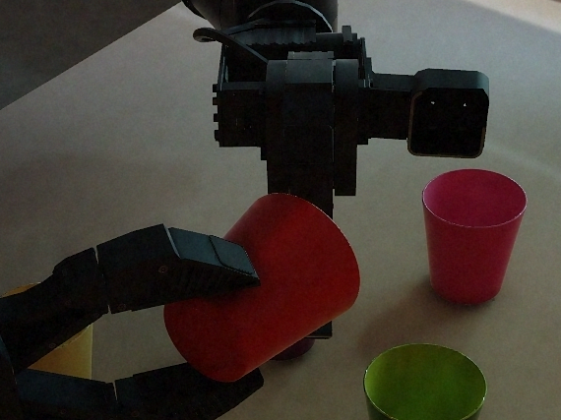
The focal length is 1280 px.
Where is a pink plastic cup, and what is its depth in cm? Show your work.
Pixel: (469, 257)
Edge pixels: (474, 169), (474, 303)
Apparent size = 303 − 169 = 134 px
Real size ≈ 10.3 cm
Depth = focal length × real size / apparent size = 1280 × 10.3 / 134 = 98.4 cm
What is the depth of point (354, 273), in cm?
65.9
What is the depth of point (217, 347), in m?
0.64
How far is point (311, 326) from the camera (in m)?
0.66
